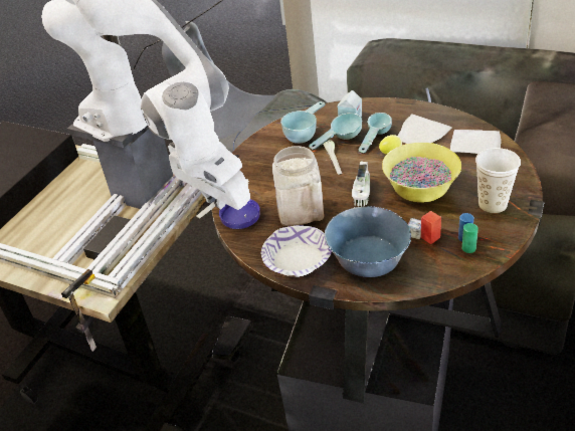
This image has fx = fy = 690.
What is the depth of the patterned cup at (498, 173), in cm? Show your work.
Actual size ≈ 14.3 cm
Opposite edges: (498, 147), (498, 212)
Apparent size = 212 - 147 = 65 px
Distance from the camera = focal length · actual size / apparent size = 690 · 14.3 / 65 = 151.8 cm
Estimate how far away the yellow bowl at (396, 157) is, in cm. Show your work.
Actual size ≈ 16.8 cm
Opposite edges: (384, 172), (460, 172)
Apparent size = 460 - 384 = 76 px
Distance from the camera = focal length · actual size / apparent size = 690 · 16.8 / 76 = 152.5 cm
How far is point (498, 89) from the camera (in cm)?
256.7
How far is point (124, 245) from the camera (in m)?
1.907
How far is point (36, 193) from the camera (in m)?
2.178
